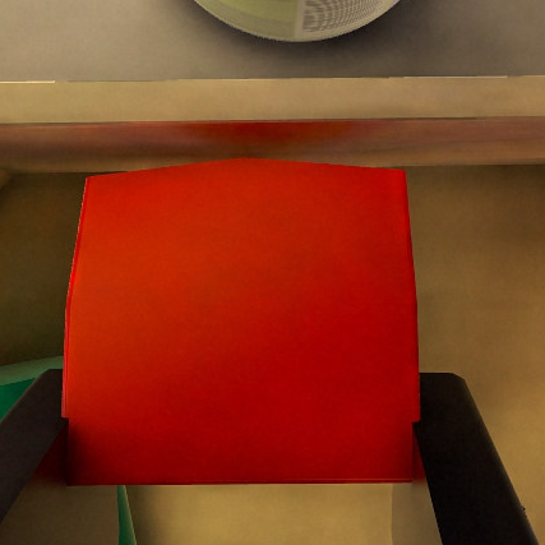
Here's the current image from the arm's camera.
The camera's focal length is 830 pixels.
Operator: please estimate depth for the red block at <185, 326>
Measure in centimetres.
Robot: 6.8
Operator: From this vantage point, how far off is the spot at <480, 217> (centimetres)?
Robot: 14.1
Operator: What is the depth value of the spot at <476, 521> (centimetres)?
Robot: 5.1
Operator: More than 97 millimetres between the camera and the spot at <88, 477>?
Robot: No
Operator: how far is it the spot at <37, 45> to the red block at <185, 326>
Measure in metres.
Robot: 0.094
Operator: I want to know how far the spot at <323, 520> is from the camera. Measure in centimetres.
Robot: 14.4
